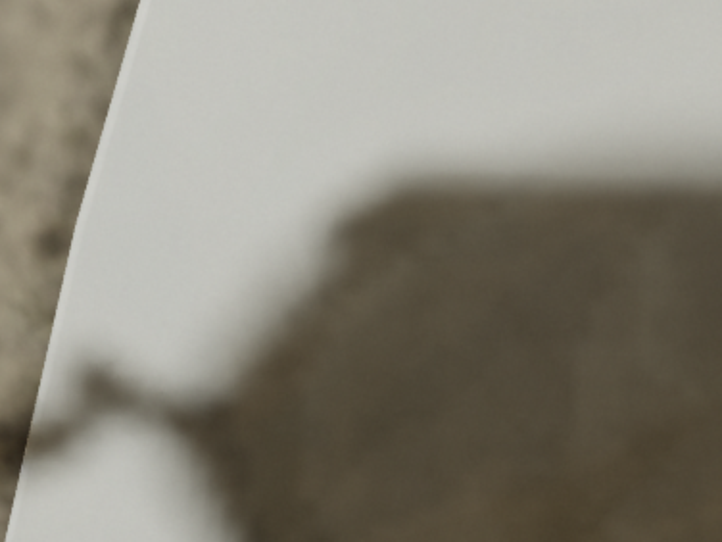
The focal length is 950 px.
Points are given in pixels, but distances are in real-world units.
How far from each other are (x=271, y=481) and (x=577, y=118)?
0.064m

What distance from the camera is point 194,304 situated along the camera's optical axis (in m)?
0.123

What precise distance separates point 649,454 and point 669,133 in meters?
0.046

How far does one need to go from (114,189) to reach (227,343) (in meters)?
0.025

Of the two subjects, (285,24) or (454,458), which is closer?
(285,24)

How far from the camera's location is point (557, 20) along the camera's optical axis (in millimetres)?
113

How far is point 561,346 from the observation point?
0.425 ft

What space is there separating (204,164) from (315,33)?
2.0 centimetres

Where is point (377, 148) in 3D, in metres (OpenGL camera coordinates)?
(0.002, 0.015, -0.117)

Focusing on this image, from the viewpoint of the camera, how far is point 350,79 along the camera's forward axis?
0.114 m

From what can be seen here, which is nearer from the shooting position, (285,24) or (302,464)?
(285,24)

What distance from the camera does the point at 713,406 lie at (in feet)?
0.442

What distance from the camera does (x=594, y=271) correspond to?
126mm

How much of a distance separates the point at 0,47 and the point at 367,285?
5.5 centimetres

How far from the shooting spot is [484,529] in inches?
5.52

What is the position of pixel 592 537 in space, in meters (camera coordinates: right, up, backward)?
(0.034, -0.039, -0.142)

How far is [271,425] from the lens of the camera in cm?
13.1

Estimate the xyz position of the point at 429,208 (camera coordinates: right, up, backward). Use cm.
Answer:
(0.8, 0.8, -12.1)

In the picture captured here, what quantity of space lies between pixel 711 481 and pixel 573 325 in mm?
33

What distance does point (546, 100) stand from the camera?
11.7cm
